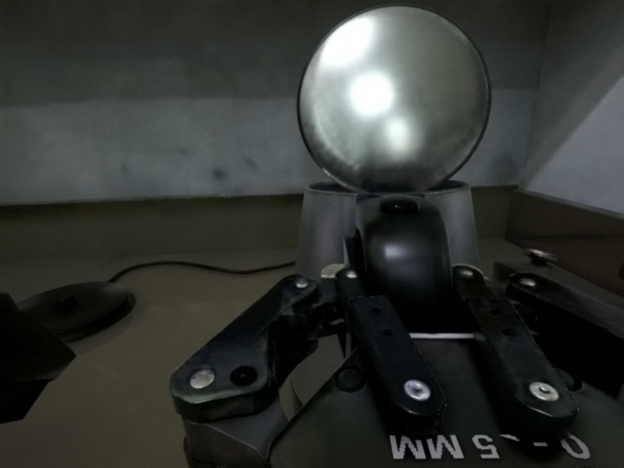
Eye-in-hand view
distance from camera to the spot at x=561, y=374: 81 mm
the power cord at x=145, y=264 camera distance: 578 mm
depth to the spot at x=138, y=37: 536 mm
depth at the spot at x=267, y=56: 560 mm
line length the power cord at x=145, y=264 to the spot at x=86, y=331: 210 mm
